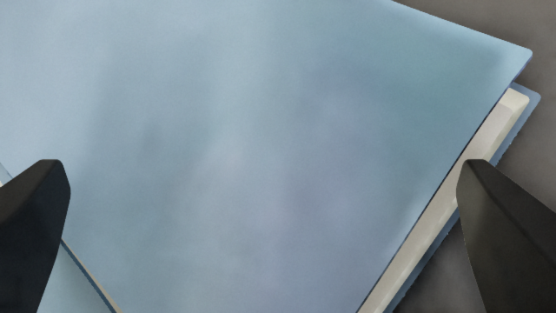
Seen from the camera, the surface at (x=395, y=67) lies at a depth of 12 centimeters.
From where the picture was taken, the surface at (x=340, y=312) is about 11 centimeters away.
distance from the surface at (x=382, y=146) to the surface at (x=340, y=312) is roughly 4 centimeters
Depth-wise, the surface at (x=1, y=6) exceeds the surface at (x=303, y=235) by 9 centimeters.
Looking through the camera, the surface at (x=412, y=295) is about 14 centimeters away.
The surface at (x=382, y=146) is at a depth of 12 centimeters.
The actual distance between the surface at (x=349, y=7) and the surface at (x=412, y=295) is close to 7 centimeters.
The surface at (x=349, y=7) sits 13 centimeters from the camera.
